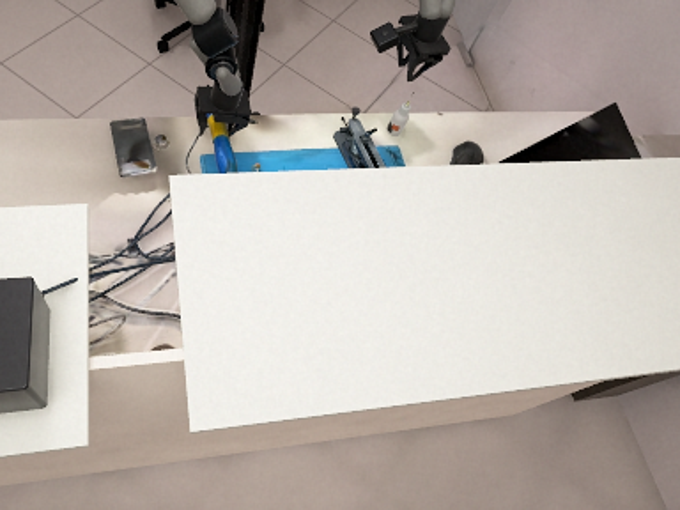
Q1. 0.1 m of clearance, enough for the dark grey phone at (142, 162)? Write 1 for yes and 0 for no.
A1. 1

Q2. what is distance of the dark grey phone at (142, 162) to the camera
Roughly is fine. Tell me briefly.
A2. The depth is 1.09 m.

